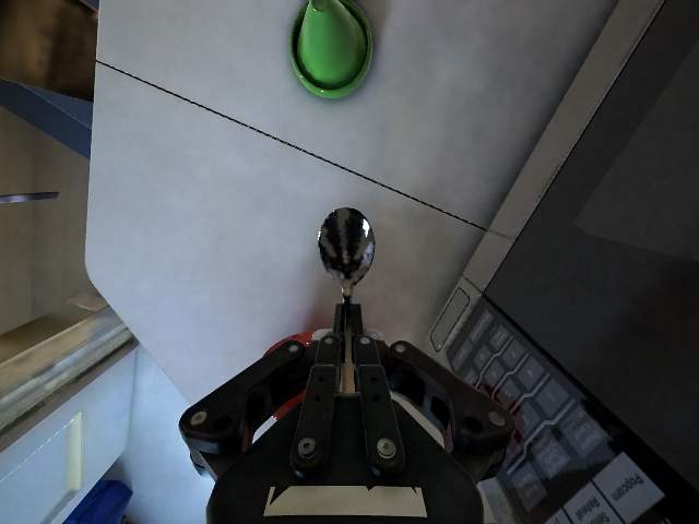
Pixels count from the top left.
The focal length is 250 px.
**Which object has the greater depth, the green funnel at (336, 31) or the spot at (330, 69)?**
The spot at (330, 69)

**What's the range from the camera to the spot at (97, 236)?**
28.0 centimeters

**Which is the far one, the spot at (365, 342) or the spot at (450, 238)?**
The spot at (450, 238)

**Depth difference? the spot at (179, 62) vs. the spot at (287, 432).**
13.4 centimeters

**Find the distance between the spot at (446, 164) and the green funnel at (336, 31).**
14.3 centimeters

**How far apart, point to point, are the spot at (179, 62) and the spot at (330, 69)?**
14.1 centimeters

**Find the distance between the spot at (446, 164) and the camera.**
24.8 centimeters

